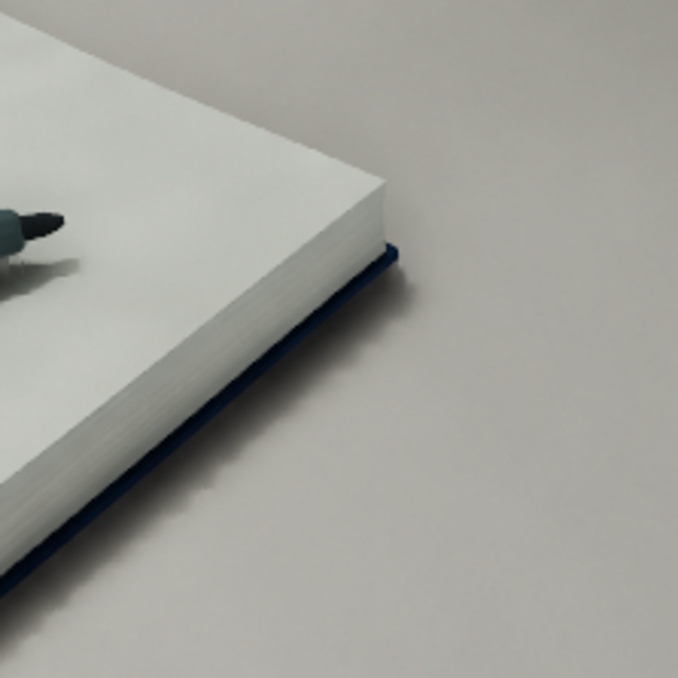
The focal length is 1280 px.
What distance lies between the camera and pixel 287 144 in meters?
0.230

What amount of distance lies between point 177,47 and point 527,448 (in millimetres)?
142

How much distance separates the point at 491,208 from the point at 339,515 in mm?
76

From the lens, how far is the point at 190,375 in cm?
20.1

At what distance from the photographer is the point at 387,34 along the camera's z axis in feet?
0.953

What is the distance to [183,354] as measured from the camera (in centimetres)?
19.7

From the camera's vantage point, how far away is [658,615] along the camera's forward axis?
0.178m

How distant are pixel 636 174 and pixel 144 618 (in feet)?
0.419

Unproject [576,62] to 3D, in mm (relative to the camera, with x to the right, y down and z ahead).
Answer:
(52, -61, 276)

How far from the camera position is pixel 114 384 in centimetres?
19.0

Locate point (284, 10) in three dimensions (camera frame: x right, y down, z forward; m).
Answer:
(-0.013, -0.079, 0.302)

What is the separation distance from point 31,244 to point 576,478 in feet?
0.320

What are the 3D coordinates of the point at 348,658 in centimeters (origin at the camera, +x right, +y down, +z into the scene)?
(0.1, 4.3, 17.7)

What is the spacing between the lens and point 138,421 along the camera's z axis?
0.196 metres

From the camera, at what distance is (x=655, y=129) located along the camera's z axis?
0.842ft

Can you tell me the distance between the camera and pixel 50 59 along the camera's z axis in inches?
10.36
